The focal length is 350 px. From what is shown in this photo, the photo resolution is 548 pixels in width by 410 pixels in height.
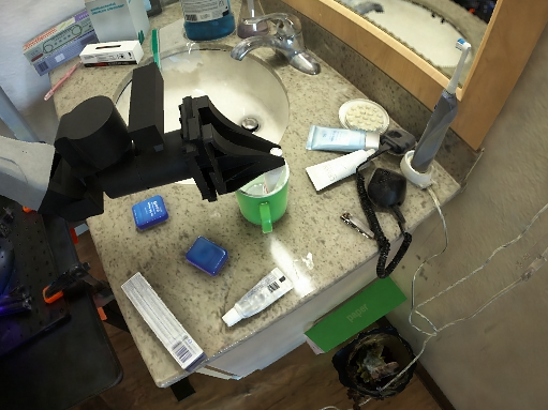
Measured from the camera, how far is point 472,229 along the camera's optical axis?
1.894 ft

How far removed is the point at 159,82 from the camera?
1.039ft

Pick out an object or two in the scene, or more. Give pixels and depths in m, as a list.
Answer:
- white tube (349, 167): 0.528 m
- trash bin (401, 348): 1.008 m
- blue mouthwash bottle (209, 16): 0.699 m
- blue floss box (142, 214): 0.505 m
- toothpaste carton (141, 295): 0.428 m
- small white box (118, 51): 0.697 m

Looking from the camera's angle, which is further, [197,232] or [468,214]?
[468,214]

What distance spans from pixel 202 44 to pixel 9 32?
53.5cm

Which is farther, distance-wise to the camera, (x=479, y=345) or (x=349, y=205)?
(x=479, y=345)

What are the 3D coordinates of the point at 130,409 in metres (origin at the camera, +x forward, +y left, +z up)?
(1.091, 0.540, -0.764)

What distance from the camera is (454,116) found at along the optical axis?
40.8 cm

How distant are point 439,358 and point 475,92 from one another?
840 mm

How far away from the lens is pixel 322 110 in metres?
0.622

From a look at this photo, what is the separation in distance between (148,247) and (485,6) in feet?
1.863

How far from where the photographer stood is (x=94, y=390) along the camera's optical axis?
452 millimetres

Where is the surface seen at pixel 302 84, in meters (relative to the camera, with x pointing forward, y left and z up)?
(0.661, -0.056, 0.237)

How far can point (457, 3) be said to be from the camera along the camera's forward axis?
370 mm

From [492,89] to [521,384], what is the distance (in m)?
0.666

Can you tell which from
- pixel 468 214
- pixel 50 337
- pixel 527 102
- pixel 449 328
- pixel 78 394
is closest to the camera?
pixel 527 102

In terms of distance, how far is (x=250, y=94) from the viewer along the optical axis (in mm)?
831

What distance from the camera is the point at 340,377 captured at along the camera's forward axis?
3.063 ft
